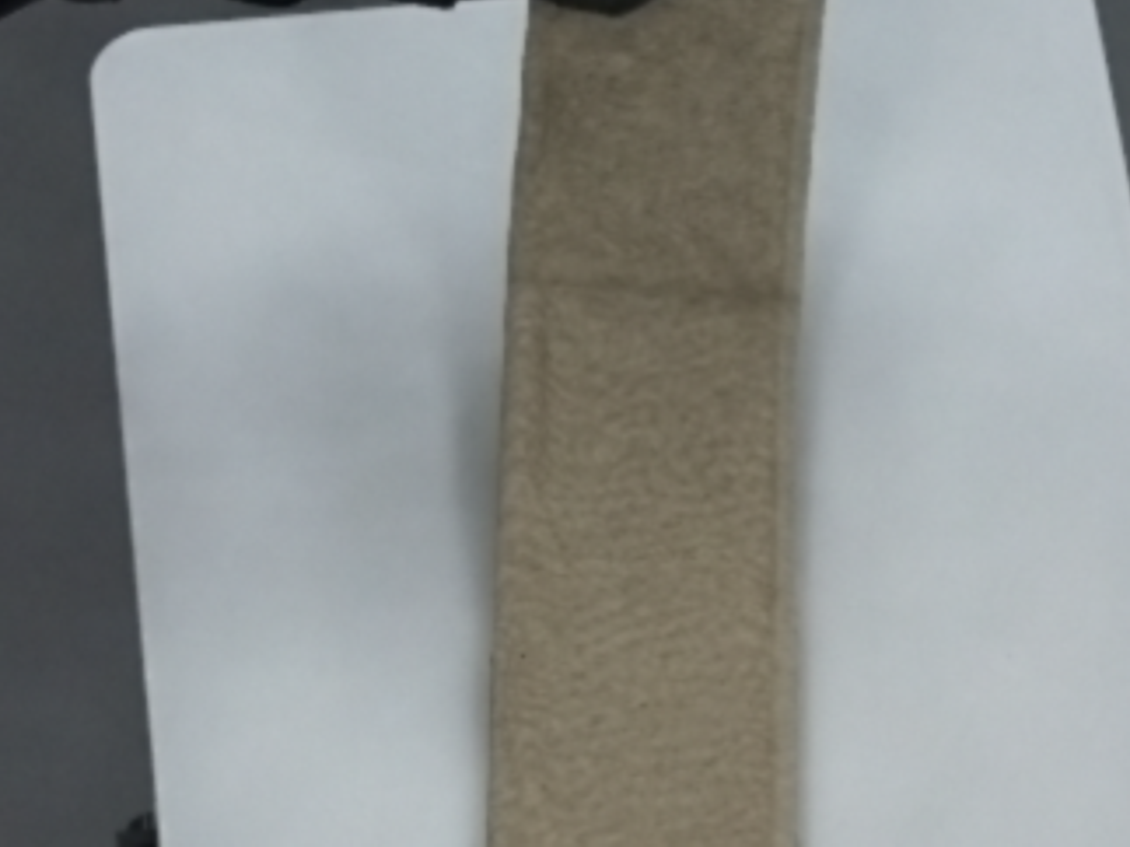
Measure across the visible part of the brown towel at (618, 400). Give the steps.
Physical span ≈ 16.6 cm
Edges: (500, 396), (793, 406)
Span in pixels = √((793 - 500)² + (406 - 396)²) = 293 px
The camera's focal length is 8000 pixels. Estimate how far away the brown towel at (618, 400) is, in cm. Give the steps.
Depth = focal length × physical span / span in pixels = 8000 × 16.6 / 293 = 453.2 cm
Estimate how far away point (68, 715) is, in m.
5.365
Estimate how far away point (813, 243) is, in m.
4.641
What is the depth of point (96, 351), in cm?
555.4
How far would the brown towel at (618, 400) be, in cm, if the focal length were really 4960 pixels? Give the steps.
Depth = focal length × physical span / span in pixels = 4960 × 16.6 / 293 = 281.0 cm
